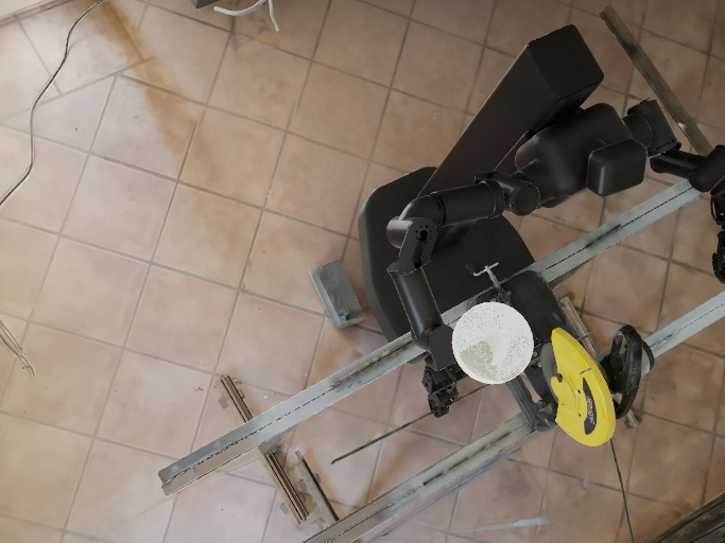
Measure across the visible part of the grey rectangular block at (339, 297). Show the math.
Real span ≈ 22.5 cm
Edges: (324, 264), (351, 324)
Span in pixels = √((351 − 324)² + (324 − 264)²) = 66 px
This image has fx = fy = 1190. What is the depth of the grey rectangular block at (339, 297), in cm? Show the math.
Depth = focal length × real span ÷ span in pixels = 1190 × 22.5 ÷ 66 = 405.7 cm
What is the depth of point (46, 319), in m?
3.888
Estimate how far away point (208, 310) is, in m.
4.051
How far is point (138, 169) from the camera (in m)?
4.103
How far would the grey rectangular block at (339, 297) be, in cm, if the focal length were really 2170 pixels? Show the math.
Depth = focal length × real span ÷ span in pixels = 2170 × 22.5 ÷ 66 = 739.8 cm
